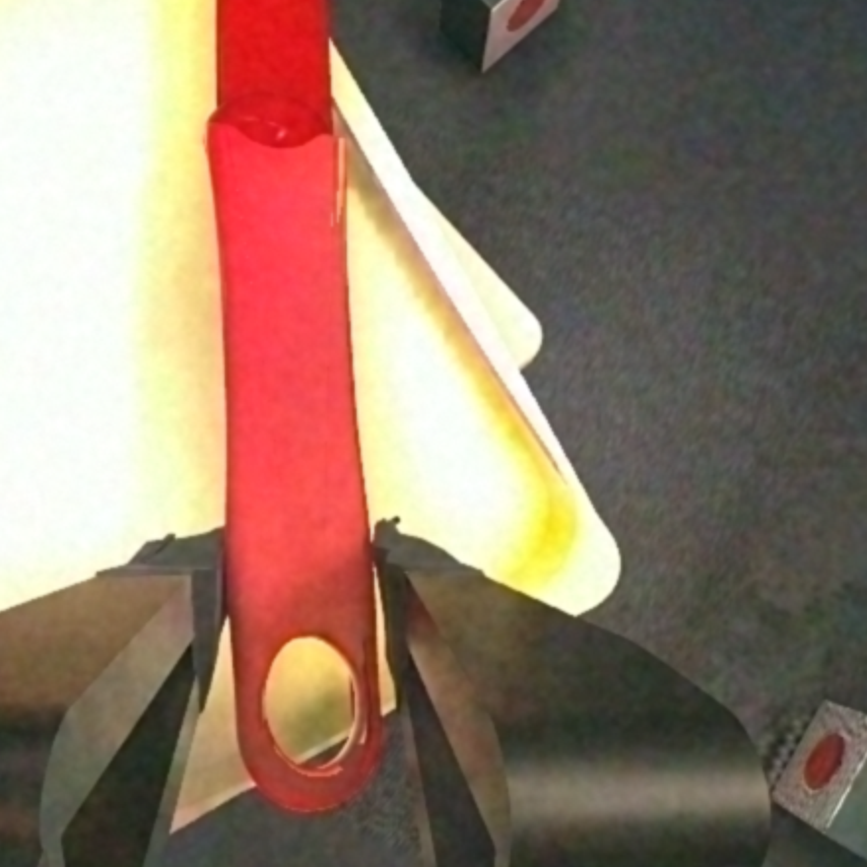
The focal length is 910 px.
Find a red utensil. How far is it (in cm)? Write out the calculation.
Location: (304, 274)
Endpoints: (223, 319), (350, 312)
Span in pixels = sqrt((350 - 223)**2 + (319 - 312)**2) = 127 px
Real span ~ 2.1 cm
Depth = focal length * real span / span in pixels = 910 * 2.1 / 127 = 15.0 cm
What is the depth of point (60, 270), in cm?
19.8
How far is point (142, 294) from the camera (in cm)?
19.7
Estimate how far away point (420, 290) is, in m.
0.194
